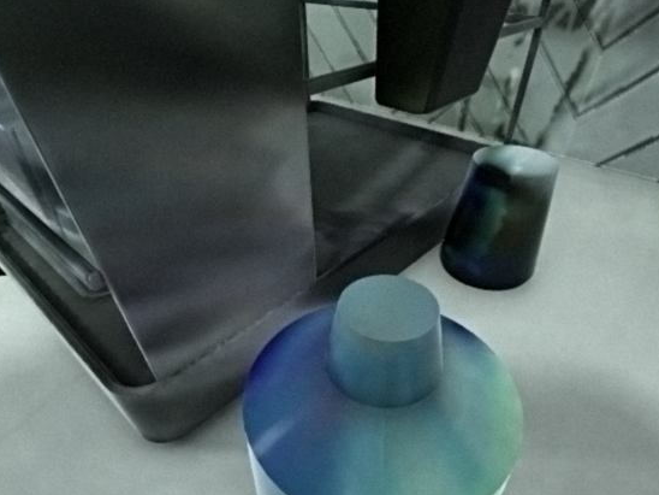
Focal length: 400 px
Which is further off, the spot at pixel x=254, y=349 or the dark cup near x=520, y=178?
The dark cup near x=520, y=178.
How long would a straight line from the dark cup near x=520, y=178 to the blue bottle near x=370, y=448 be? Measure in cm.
24.0 cm.
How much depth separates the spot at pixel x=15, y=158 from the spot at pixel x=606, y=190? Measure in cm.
22.1 cm.
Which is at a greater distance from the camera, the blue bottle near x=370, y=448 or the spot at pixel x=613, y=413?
The spot at pixel x=613, y=413.
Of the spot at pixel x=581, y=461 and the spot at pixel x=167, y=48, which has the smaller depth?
The spot at pixel x=167, y=48.
